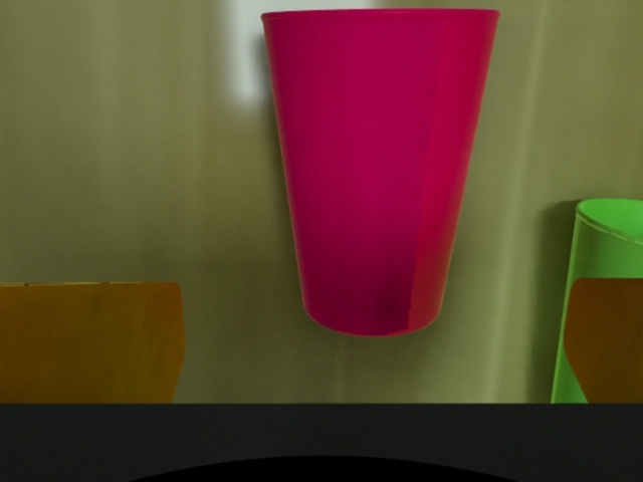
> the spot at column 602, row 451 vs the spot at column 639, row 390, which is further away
The spot at column 639, row 390.
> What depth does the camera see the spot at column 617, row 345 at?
8.8 centimetres.
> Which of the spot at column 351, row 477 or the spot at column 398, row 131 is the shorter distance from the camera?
The spot at column 351, row 477.
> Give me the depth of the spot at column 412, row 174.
13.7 centimetres.
